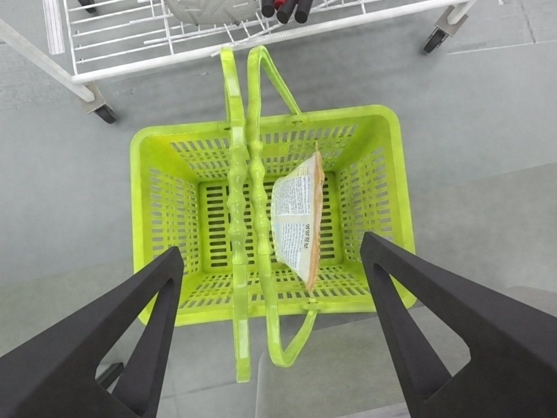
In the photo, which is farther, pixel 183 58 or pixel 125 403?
pixel 183 58

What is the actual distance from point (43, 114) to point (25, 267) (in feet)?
1.043

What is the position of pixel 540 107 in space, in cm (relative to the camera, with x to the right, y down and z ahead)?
(52.7, -20.6, 53.1)

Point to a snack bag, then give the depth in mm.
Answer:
[302, 236], 299 mm

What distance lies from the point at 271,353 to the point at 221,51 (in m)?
0.219

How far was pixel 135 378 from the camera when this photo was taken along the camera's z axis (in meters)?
0.084

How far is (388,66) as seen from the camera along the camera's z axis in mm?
524

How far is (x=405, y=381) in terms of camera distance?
8.9 cm

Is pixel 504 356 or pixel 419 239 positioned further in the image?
pixel 419 239

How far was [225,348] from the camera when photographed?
0.450 metres

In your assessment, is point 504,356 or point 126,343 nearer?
point 504,356

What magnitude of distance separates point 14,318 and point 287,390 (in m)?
0.563

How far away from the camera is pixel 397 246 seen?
0.095m

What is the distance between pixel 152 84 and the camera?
1.624 feet

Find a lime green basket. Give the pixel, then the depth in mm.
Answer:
(380, 132), 333 mm

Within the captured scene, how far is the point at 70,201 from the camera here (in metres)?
0.462

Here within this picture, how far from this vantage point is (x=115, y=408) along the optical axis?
0.209 feet

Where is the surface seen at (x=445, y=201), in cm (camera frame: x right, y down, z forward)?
(32.8, -1.4, 50.1)

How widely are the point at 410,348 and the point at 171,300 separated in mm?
97
